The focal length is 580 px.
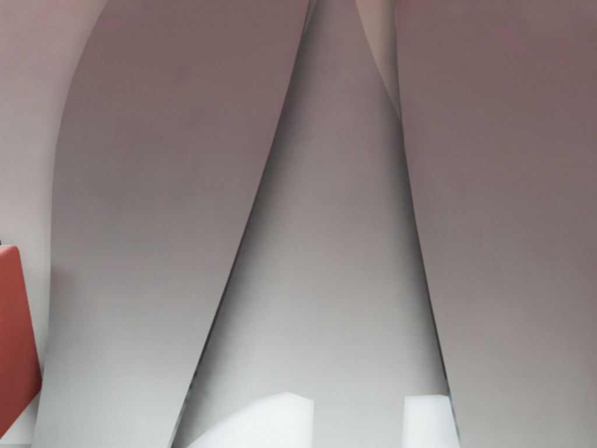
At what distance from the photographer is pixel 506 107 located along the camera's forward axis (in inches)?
3.57

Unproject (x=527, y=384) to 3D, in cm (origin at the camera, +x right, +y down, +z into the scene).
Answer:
(2.9, 2.0, 7.3)

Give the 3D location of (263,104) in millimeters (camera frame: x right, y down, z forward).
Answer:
(-6, -19, 93)

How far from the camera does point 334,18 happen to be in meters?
0.111

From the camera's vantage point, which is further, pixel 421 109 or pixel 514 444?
pixel 421 109

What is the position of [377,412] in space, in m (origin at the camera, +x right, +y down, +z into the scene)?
(0.011, 0.027, 0.082)

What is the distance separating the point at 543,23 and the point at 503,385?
0.201 feet

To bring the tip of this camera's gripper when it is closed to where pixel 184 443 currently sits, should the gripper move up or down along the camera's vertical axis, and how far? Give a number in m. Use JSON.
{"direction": "down", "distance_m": 0.019}

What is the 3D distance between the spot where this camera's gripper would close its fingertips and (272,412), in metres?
0.020

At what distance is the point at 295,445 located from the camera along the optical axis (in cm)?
8.3

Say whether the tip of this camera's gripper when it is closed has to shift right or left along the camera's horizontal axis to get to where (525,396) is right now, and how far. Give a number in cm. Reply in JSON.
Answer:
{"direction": "right", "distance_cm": 2.4}

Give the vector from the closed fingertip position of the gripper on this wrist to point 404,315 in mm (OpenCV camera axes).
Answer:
(11, 2, 11)

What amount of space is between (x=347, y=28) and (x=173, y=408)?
2.93 inches

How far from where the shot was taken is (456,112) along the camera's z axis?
9.1 centimetres

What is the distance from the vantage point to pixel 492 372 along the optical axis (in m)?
0.074

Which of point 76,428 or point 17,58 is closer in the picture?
point 76,428

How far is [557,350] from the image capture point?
0.074 metres

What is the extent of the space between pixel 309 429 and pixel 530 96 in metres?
0.061

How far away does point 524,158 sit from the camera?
0.086 metres

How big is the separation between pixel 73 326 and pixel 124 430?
0.63 inches

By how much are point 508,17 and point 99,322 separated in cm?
8.2

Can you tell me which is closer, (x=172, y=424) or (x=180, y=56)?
(x=172, y=424)

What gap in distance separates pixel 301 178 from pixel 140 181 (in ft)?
0.086

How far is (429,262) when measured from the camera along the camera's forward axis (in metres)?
0.080

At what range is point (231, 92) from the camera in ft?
0.310
